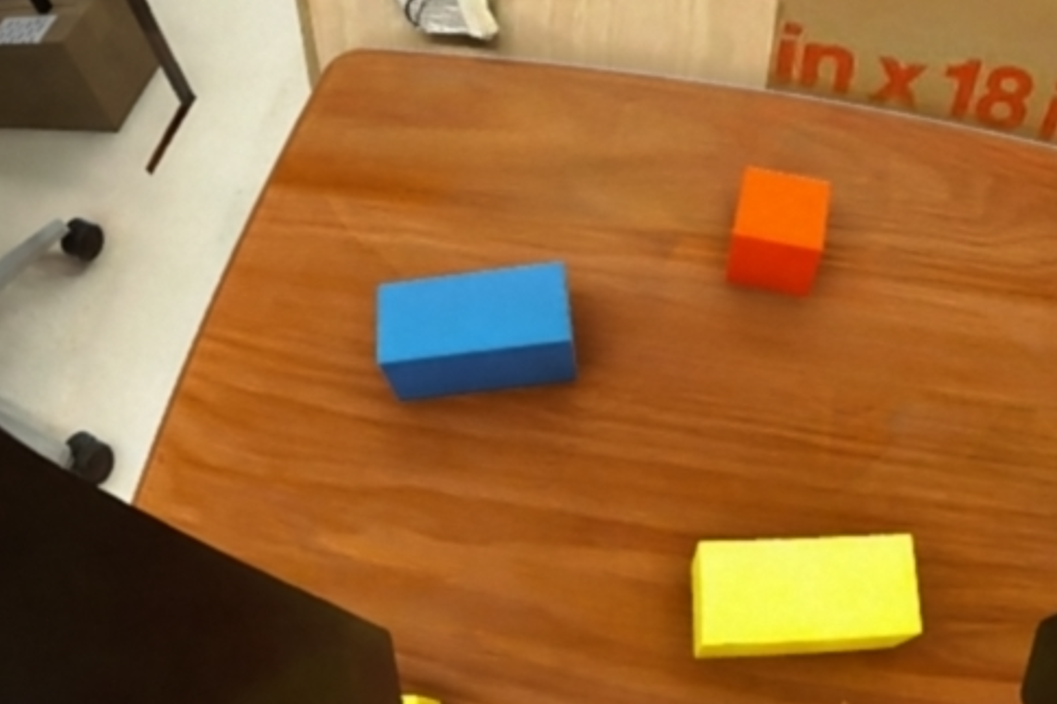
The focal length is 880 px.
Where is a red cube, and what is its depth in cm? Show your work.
Position in the image: (770, 205)
Opposite edges: (768, 289), (790, 174)
Apparent size = √((790 − 768)² + (289 − 174)²) = 117 px
True size ≈ 4.0 cm
Distance = focal length × true size / apparent size = 880 × 4.0 / 117 = 30.1 cm
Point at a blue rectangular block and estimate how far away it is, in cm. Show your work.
Position in the image: (491, 317)
Opposite edges: (377, 344), (570, 321)
Apparent size = √((570 − 377)² + (344 − 321)²) = 194 px
True size ≈ 6.0 cm
Distance = focal length × true size / apparent size = 880 × 6.0 / 194 = 27.2 cm
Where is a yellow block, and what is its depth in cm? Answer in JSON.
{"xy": [831, 609], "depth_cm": 22.4}
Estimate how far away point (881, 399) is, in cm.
28.4
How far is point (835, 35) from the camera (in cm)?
34.7
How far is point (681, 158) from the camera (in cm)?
32.9
